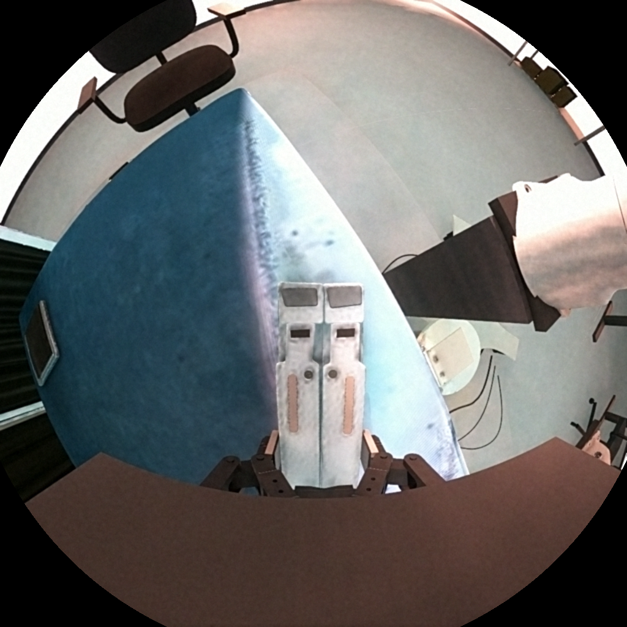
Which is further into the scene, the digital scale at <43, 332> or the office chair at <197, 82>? the office chair
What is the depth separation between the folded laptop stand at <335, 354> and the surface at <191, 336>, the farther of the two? 0.05 meters
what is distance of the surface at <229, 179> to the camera 0.21 meters
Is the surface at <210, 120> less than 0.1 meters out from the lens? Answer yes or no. no
